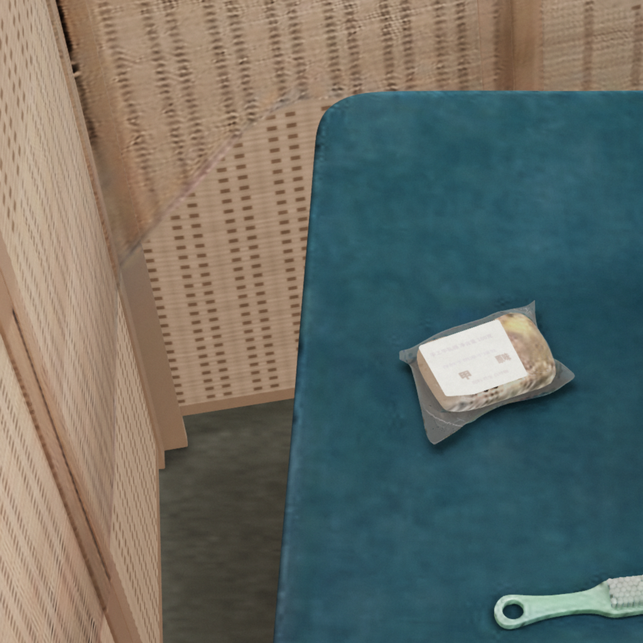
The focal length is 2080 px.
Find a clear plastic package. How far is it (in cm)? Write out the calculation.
Pixel: (487, 363)
Opposite edges: (418, 396), (546, 340)
Size in the image = sqrt((546 - 418)^2 + (396 - 340)^2) = 140 px
Real size ≈ 12.9 cm
Distance from the camera = focal length * real size / size in the image = 2080 * 12.9 / 140 = 191.7 cm
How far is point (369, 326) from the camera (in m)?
1.970
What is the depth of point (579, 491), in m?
1.851
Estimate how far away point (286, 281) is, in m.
2.530
